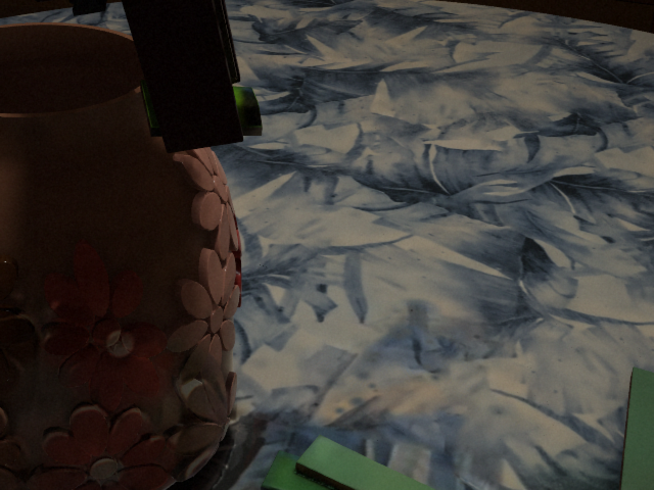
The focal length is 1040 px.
Which one is closer to the lens, the spot at pixel x=464, y=135 or the spot at pixel x=213, y=291, in this image?

the spot at pixel x=213, y=291

Let me know the depth of the spot at pixel x=15, y=390.

39.6 cm

The spot at pixel x=285, y=420 is how far from the camera?

51.7 cm

Is the spot at pixel x=154, y=186 less than 60 cm from the camera? (yes/no)

yes

So how far away from us is the spot at pixel x=49, y=263 in this picture?

38.0 cm

